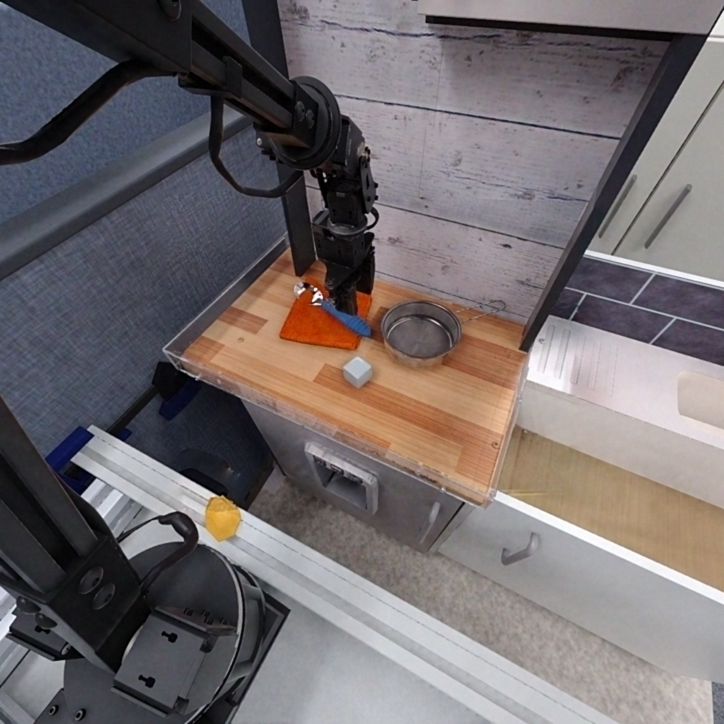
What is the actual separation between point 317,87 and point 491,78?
0.176m

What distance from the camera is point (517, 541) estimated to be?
19.19 inches

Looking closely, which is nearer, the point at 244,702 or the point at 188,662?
the point at 188,662

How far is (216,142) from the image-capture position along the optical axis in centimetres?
16.6

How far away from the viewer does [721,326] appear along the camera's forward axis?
1.215ft

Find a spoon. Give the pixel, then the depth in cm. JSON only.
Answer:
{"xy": [317, 297], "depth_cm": 50.4}

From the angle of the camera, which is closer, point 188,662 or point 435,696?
point 188,662

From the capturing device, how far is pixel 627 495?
0.416 metres

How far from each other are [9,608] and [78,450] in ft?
0.461

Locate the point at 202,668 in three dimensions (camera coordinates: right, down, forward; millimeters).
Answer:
(-72, 138, 159)

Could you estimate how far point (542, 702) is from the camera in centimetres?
25.6

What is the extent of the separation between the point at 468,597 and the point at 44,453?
2.533 ft

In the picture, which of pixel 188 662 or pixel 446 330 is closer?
pixel 188 662

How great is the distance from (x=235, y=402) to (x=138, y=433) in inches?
7.57

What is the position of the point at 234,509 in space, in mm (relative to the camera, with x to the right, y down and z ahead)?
(-122, 141, 337)

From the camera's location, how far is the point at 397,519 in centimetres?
62.8

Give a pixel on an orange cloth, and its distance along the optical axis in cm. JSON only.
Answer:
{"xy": [297, 325], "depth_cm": 47.4}

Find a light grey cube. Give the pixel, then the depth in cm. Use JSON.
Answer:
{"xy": [357, 373], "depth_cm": 40.6}

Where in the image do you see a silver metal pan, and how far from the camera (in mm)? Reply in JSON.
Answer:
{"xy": [411, 339], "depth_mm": 462}

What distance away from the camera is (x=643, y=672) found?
658 mm

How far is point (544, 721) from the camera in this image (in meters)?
0.256
